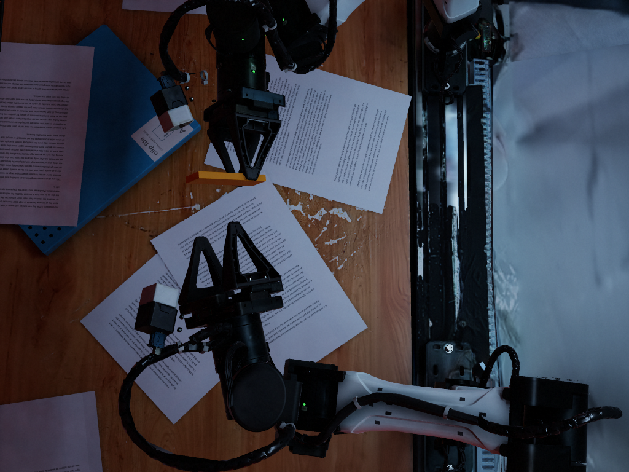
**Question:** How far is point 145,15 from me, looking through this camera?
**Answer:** 118.4 centimetres

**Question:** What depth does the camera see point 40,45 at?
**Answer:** 114.4 centimetres

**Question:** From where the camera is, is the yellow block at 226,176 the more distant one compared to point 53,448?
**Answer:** no

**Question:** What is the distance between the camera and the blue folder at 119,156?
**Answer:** 111.3 centimetres

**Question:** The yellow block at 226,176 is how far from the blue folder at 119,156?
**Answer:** 33.9 centimetres

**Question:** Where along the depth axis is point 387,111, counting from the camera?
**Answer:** 118.8 centimetres

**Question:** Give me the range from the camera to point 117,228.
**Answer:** 111.3 centimetres

